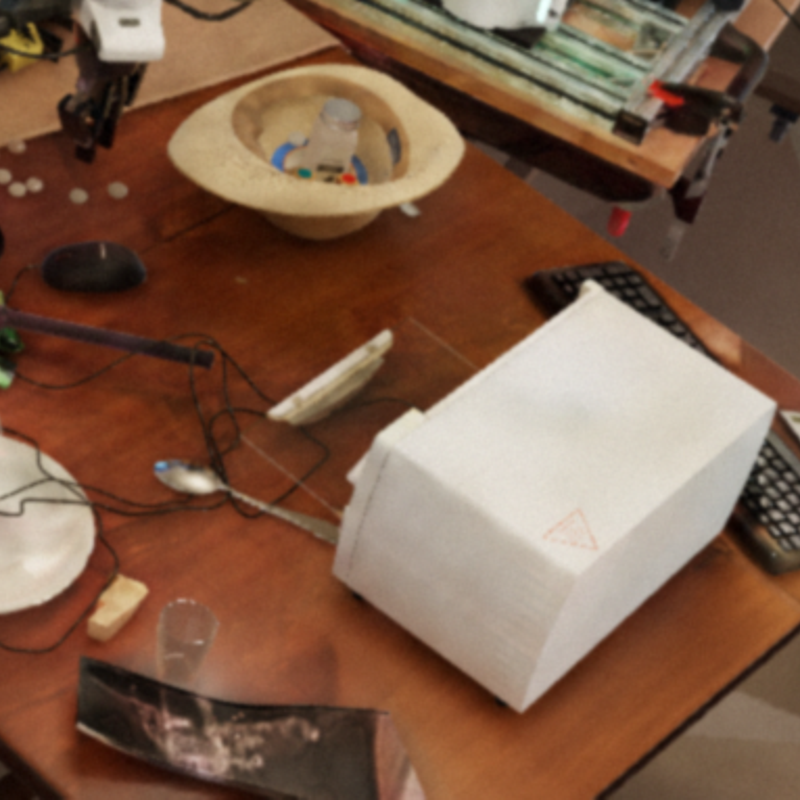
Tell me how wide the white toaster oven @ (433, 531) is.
39 cm
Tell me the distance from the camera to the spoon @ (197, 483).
236 cm
